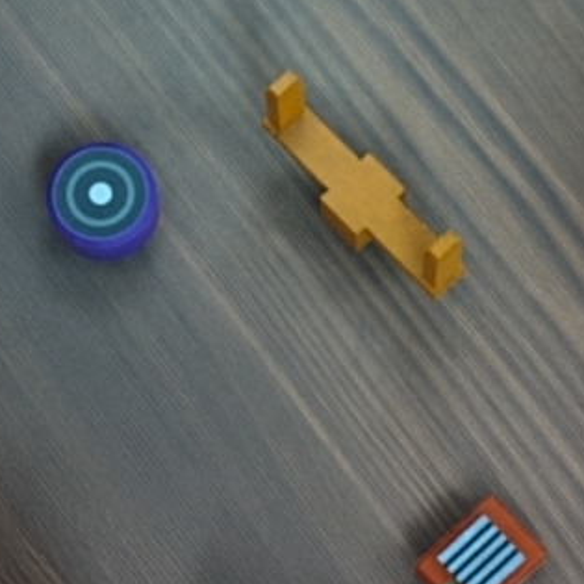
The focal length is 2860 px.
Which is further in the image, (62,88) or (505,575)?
(62,88)

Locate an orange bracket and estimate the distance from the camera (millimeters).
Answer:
[364, 214], 1177 millimeters

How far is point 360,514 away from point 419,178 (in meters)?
0.146

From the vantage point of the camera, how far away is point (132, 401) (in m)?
1.193

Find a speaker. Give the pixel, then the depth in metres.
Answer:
(89, 186), 1.186 metres

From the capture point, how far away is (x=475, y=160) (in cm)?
121.3

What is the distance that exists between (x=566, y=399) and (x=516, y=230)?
75mm

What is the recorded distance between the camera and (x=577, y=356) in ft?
3.912

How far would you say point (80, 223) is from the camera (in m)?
1.182

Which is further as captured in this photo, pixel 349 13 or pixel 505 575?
pixel 349 13

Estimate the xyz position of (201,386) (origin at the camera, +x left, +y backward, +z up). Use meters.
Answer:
(0.038, -1.194, -0.039)

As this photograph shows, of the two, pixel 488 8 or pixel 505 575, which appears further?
pixel 488 8

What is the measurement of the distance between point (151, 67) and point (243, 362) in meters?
0.135

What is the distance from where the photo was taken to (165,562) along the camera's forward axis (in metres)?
1.177

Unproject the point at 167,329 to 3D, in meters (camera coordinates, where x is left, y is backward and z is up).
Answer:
(0.052, -1.200, -0.016)

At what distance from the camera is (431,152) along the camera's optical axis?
1214 mm

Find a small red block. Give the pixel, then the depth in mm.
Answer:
(488, 534), 1151 mm

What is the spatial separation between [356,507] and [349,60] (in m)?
0.193

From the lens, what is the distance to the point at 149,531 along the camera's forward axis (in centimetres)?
118.0

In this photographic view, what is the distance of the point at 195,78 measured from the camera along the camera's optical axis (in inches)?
48.19
